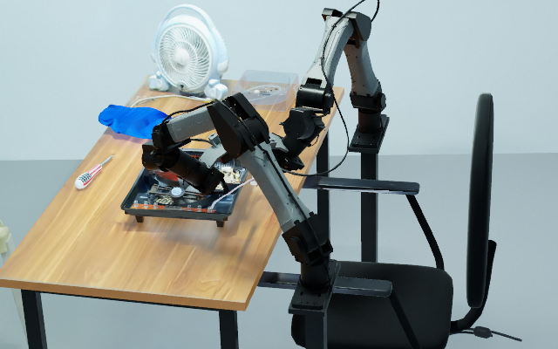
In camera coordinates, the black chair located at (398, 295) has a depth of 3.50 metres.
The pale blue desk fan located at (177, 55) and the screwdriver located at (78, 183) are 0.63 metres apart.
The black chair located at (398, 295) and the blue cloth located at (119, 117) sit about 0.92 metres from each other.
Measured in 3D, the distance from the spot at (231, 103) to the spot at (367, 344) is 0.73 metres.
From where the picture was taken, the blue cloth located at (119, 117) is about 3.77 metres away.
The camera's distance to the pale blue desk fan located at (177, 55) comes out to 3.93 metres.
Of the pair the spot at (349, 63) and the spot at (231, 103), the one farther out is the spot at (349, 63).
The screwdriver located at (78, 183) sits 3.46 metres from the camera.
